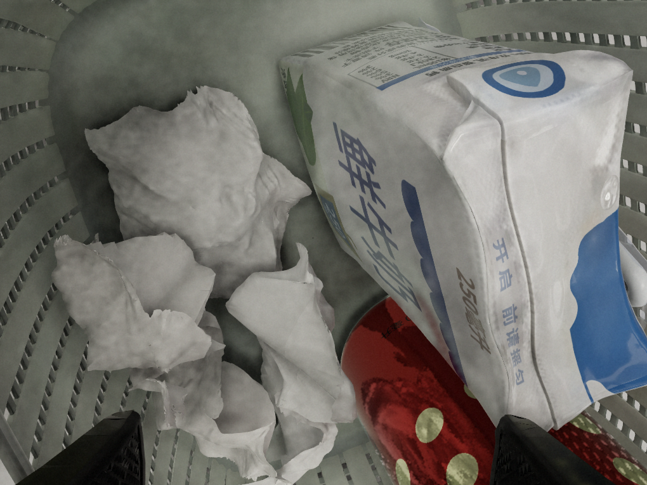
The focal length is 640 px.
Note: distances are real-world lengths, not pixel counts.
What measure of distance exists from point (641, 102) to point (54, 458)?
0.144 meters

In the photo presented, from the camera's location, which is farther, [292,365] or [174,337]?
[292,365]

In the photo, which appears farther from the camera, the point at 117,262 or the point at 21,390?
the point at 117,262

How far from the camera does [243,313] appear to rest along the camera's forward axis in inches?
6.96

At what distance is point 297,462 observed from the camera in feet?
0.664

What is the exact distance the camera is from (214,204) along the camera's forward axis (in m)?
0.177

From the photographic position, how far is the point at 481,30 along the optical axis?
192mm

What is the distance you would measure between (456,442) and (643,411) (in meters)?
0.072

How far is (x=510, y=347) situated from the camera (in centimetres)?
11.8

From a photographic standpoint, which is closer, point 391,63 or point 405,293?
point 391,63

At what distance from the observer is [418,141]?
0.105 meters

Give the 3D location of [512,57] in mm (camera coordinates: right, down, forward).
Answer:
(35, -35, 120)

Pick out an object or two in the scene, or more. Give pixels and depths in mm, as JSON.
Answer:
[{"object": "white crumpled tissue", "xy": [151, 312], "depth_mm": 161}]

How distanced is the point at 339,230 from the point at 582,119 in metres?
0.102

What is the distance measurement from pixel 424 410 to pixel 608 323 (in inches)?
2.68

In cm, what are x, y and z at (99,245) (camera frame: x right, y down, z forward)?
(-5.4, 0.1, 15.4)

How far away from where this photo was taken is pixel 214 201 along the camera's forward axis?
177mm

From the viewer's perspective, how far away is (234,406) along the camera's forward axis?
0.200m
